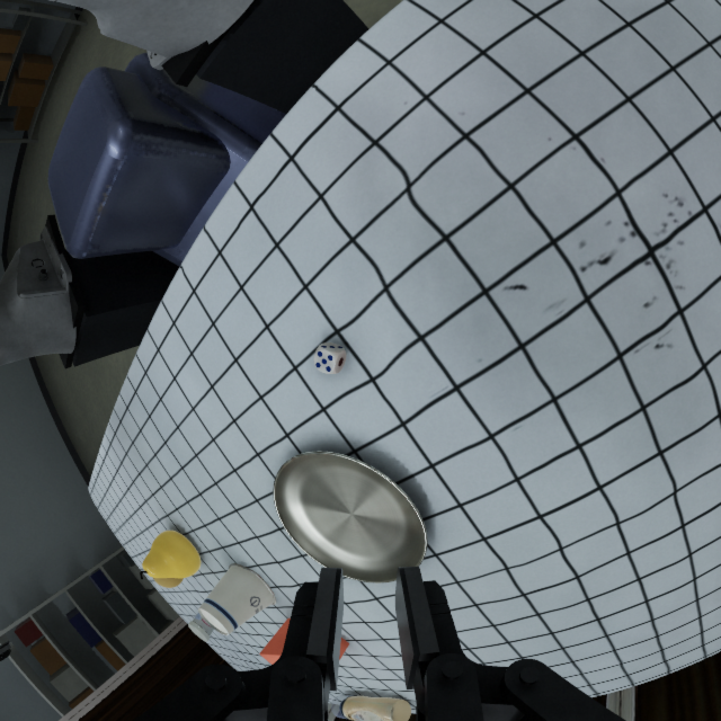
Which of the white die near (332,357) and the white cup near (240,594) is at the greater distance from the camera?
That would be the white cup.
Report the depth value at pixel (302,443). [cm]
27.5 cm or so.
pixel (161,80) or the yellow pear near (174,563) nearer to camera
Pixel (161,80) is nearer the lens.
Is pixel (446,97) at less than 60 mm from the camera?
No.
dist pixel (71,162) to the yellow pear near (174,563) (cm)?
About 54.7 cm, straight-line.
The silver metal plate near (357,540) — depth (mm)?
Roughly 280 mm.
